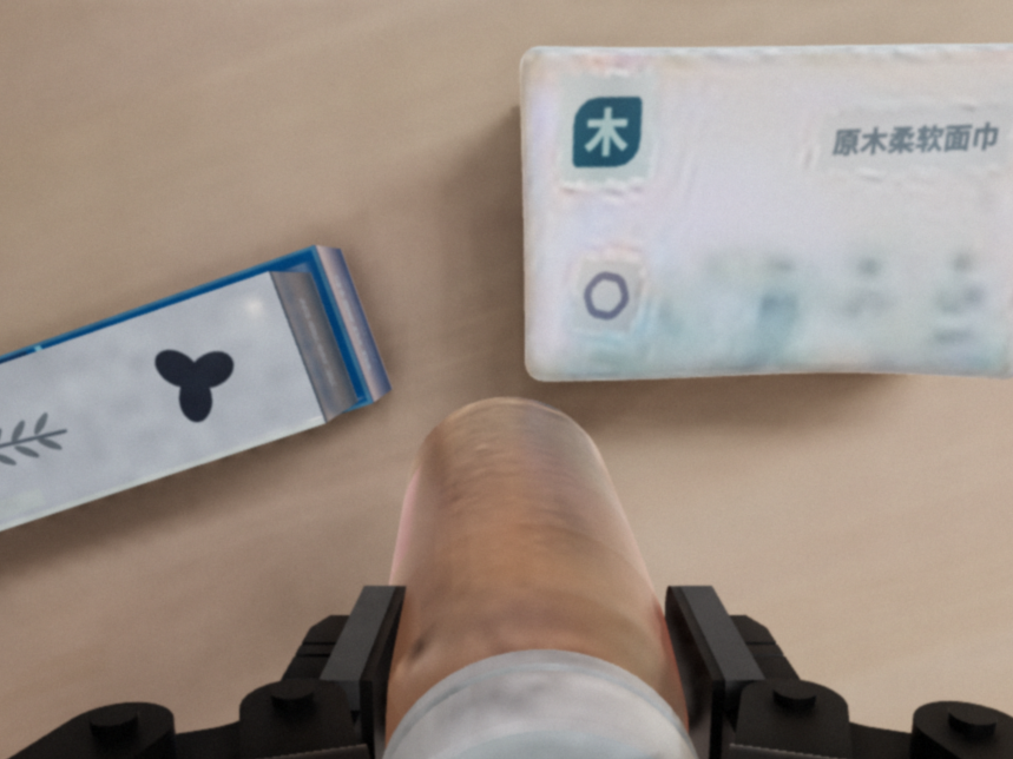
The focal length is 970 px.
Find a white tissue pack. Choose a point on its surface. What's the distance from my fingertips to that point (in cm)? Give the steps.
Where the fingertips would meet: pixel (538, 655), depth: about 15.3 cm
White tissue pack: pixel (748, 176), depth: about 26.6 cm
Ahead = object depth - fingertip depth = 26.6 - 15.3 = 11.3 cm
Right of the fingertips: about 5.8 cm
Down from the fingertips: about -11.0 cm
Distance = sqrt(ahead^2 + right^2 + down^2) = sqrt(11.3^2 + 5.8^2 + (-11.0)^2) = 16.8 cm
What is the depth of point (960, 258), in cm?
26.9
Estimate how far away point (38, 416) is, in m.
0.269
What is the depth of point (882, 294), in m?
0.272
